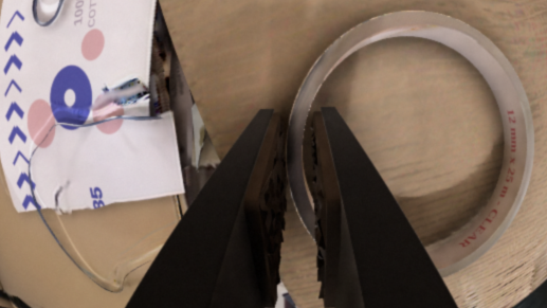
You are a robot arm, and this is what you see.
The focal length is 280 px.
**how to center the jaws on the long blue cord seen at <34, 2>? left or right, up or down, how much
Give it in centimetres.**
left 25.7 cm / up 10.1 cm

**How much further along its pointing direction must the tool tip go to reach the level of the long blue cord seen at <34, 2> (centimetres)?**
about 12.6 cm

